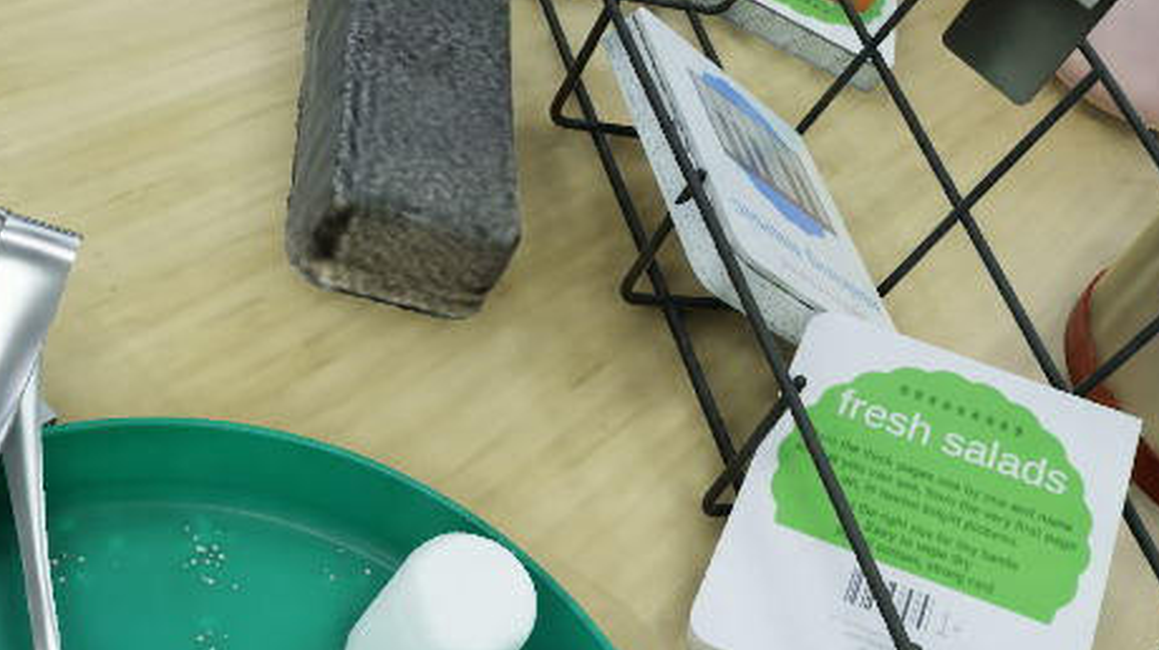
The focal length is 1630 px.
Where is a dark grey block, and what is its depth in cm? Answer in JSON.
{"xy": [399, 175], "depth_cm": 38.9}
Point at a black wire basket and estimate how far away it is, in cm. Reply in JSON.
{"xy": [865, 560], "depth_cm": 34.3}
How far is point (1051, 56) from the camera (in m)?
0.307
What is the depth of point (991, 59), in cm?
31.2
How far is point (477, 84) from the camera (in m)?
0.427
